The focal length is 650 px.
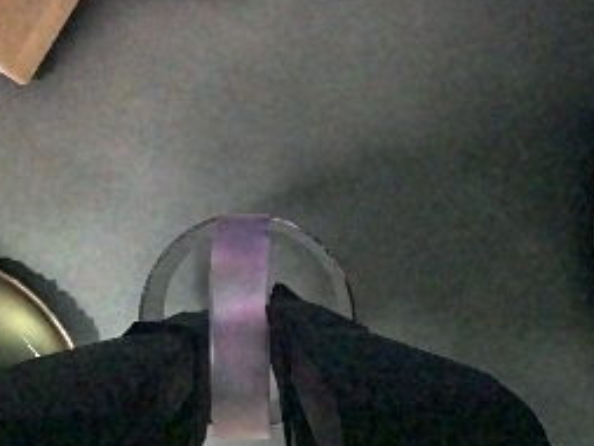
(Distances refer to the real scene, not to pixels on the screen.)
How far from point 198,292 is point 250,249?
91 millimetres

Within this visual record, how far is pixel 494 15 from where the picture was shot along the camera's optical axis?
0.740ft

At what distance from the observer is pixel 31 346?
19.9cm

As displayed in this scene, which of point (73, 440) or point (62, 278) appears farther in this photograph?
point (62, 278)

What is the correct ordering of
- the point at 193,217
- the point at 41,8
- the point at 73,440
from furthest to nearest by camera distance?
the point at 193,217 > the point at 41,8 > the point at 73,440

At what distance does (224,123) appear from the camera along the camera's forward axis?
0.221m

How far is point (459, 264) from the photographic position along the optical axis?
0.723ft

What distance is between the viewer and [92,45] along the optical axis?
0.725 ft

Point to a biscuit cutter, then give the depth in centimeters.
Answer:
(240, 285), 12.6 centimeters

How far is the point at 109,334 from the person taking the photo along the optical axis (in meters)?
0.216

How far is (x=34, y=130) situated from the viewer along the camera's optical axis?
21.9cm

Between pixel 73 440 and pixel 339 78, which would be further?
pixel 339 78

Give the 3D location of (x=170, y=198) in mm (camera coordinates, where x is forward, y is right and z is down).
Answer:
(219, -43, -8)

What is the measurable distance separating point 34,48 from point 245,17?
0.070 meters

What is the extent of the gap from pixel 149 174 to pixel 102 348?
0.128m

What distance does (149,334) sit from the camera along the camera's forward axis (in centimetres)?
11.1

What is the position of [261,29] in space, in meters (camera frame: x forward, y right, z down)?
(0.223, -0.012, -0.065)

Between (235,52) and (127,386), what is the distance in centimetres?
16.7
